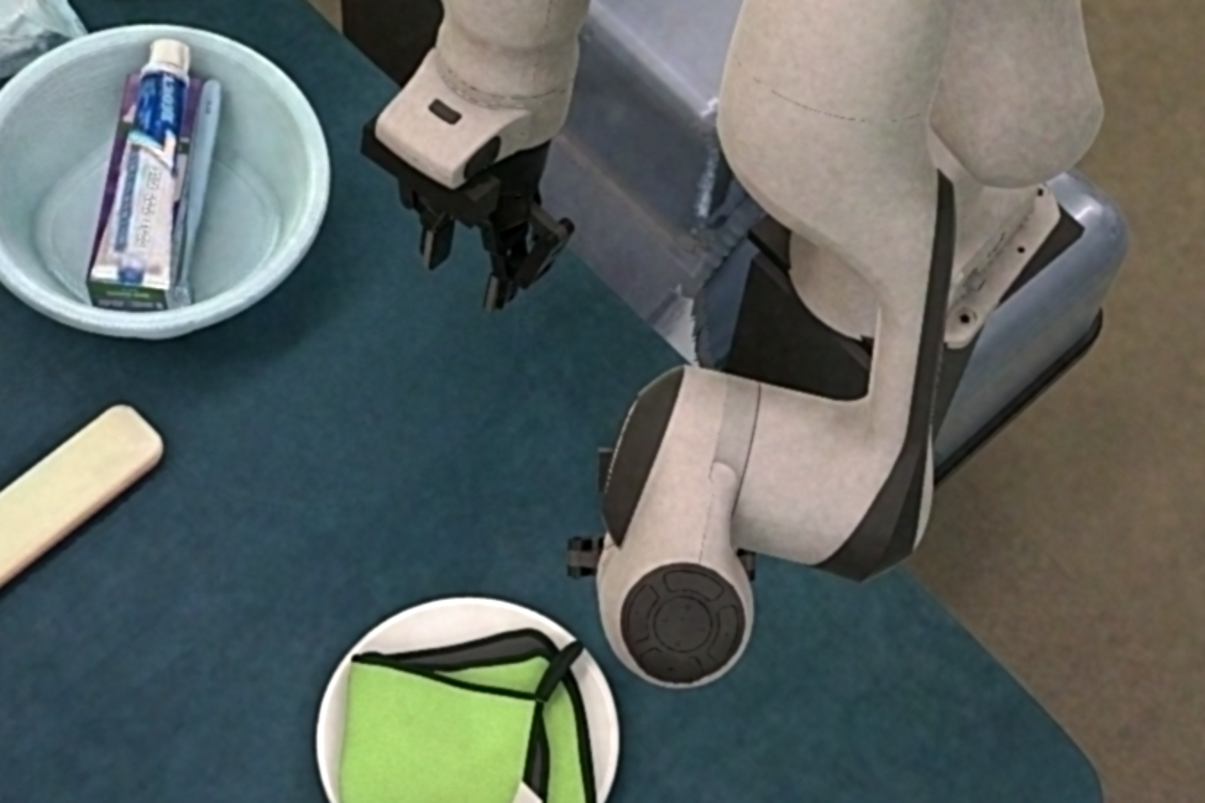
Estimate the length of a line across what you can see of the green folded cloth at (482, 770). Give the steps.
Physical size ≈ 17.1 cm
Edge pixels: (339, 782), (593, 761)
Size in the image = √((593 - 339)² + (782 - 761)²) = 255 px
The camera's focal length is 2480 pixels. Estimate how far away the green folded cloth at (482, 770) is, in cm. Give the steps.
Depth = focal length · physical size / size in the image = 2480 · 17.1 / 255 = 166.3 cm
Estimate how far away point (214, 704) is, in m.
1.699
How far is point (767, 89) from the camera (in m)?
1.259
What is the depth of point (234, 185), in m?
1.885
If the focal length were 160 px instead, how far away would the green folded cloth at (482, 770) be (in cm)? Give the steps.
Depth = focal length · physical size / size in the image = 160 · 17.1 / 255 = 10.7 cm
